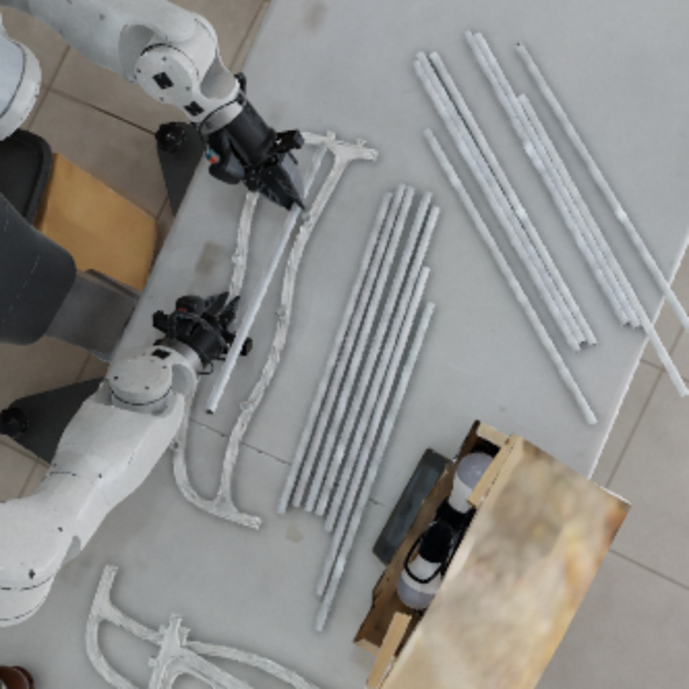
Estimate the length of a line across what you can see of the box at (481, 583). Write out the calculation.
True size ≈ 23.8 cm
Opposite edges: (403, 540), (566, 630)
Size in the image = √((566 − 403)² + (630 − 540)²) = 186 px
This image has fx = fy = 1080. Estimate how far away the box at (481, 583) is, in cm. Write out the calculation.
Depth = focal length × true size ÷ size in the image = 1080 × 23.8 ÷ 186 = 138.2 cm
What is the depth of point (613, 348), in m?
1.528
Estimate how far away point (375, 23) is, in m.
1.625
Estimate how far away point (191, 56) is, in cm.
130.4
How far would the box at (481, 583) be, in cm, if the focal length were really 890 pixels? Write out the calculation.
Depth = focal length × true size ÷ size in the image = 890 × 23.8 ÷ 186 = 113.9 cm
